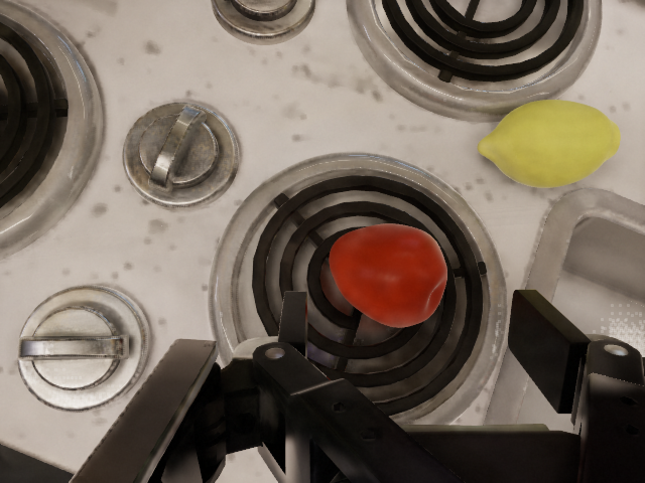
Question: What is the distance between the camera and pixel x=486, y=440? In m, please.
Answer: ~0.091 m

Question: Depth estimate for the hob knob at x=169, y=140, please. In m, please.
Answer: ~0.215 m

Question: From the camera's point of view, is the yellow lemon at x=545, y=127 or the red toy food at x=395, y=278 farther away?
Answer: the yellow lemon

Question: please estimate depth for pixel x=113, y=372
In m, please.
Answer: ~0.207 m

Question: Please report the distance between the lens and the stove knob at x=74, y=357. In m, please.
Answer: ~0.197 m

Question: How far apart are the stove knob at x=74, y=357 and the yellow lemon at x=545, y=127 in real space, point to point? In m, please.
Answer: ~0.217 m

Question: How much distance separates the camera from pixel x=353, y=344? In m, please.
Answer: ~0.217 m

